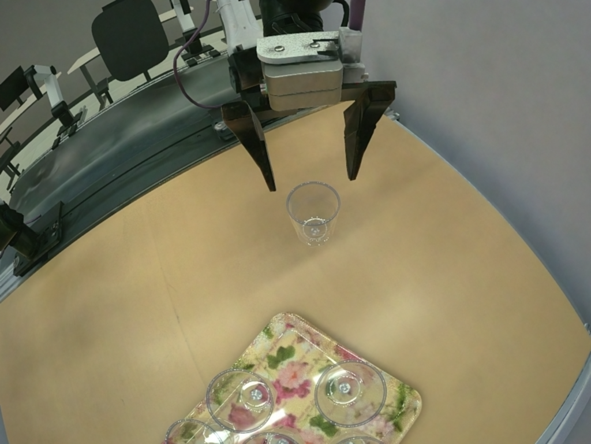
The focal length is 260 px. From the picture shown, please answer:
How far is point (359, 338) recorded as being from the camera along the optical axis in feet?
0.919

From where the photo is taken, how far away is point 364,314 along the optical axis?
0.969 feet

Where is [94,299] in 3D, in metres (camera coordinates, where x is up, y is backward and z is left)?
(-0.130, -0.331, 0.336)

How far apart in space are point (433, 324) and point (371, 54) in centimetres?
56.8

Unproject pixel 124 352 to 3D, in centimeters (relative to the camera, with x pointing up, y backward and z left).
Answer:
(-18.8, -28.5, 24.7)

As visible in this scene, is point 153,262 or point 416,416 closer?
point 416,416

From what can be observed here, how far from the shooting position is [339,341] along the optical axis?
28.1cm

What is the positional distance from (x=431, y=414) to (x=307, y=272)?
0.244 m

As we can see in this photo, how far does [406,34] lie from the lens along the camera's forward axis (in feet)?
1.266

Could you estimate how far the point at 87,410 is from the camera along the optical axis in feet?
0.755

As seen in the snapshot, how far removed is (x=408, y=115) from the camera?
0.516 meters

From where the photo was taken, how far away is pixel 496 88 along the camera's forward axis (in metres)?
0.289

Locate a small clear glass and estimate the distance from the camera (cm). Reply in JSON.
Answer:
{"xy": [320, 214], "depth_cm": 36.1}

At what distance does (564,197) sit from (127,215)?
759 millimetres

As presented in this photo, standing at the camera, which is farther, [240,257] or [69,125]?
[69,125]

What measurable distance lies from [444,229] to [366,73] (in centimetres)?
29.5

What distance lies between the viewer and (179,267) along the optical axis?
35.2 cm

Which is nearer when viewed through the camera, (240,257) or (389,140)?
(240,257)
